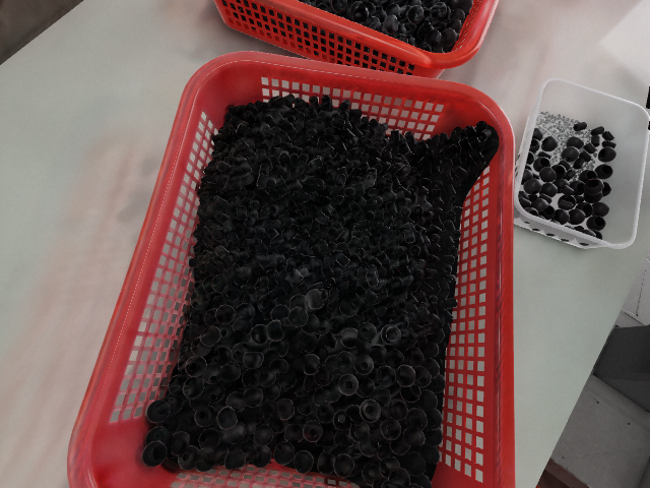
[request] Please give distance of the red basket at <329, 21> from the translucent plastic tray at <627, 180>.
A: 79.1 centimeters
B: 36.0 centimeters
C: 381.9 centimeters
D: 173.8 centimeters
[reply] B
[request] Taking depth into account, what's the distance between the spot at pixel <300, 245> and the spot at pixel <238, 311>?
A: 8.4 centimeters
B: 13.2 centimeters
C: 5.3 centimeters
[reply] A
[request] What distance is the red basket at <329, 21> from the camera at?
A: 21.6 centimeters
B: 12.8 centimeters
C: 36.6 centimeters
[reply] C
